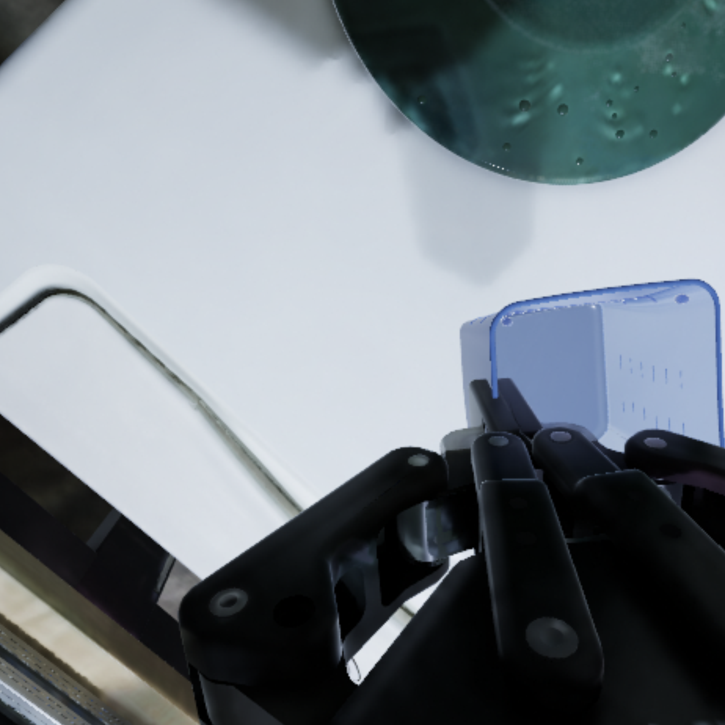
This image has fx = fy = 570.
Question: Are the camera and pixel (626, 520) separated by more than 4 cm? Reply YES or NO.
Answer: YES

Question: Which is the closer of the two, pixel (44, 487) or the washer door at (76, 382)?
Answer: the washer door at (76, 382)

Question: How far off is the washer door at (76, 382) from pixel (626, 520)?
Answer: 31.6 cm

